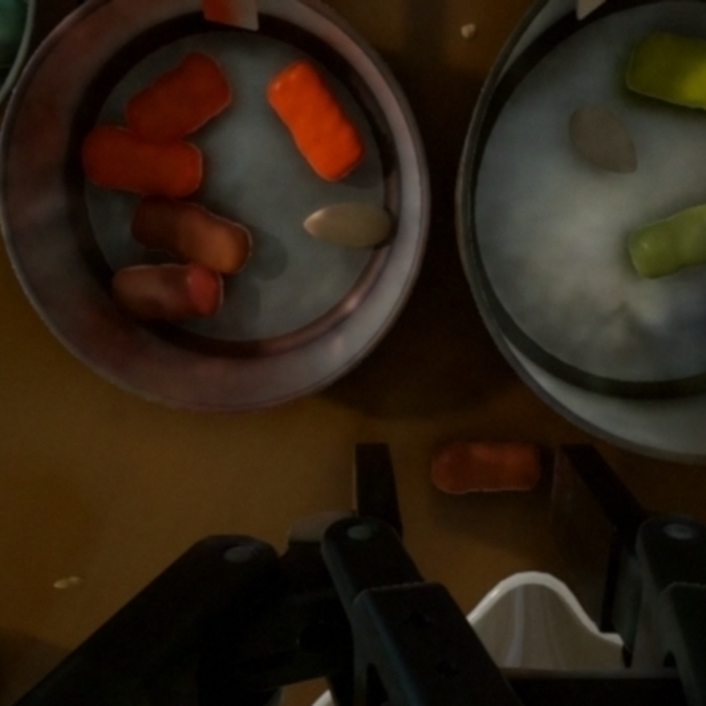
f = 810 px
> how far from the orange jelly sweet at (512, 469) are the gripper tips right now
0.013 m
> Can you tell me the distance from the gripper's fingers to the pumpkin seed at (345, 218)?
0.061 m
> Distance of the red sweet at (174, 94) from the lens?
0.150 m
